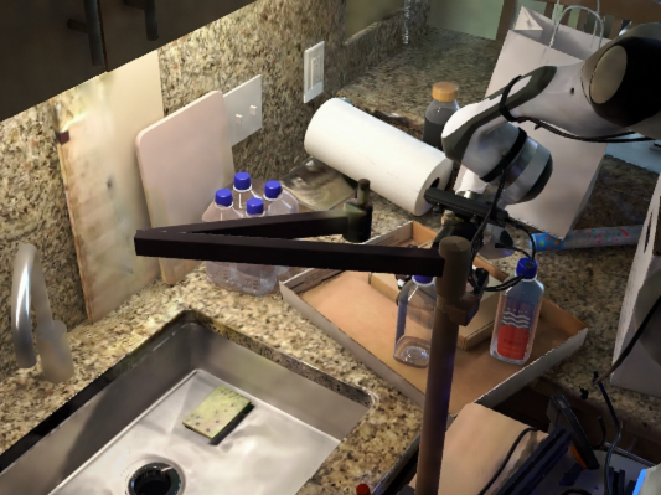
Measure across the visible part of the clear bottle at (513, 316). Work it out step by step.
Actual span ≈ 6.1 cm
Edges: (496, 313), (536, 321)
Span in the image = sqrt((536 - 496)^2 + (321 - 313)^2) = 41 px
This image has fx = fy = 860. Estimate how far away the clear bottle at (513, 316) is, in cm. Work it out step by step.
Depth = focal length * actual span / span in the image = 860 * 6.1 / 41 = 128.0 cm
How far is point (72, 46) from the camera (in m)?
0.857
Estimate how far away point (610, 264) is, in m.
1.587
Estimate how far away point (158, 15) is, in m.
0.944
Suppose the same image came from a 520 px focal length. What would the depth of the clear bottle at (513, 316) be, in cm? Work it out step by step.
Depth = focal length * actual span / span in the image = 520 * 6.1 / 41 = 77.4 cm
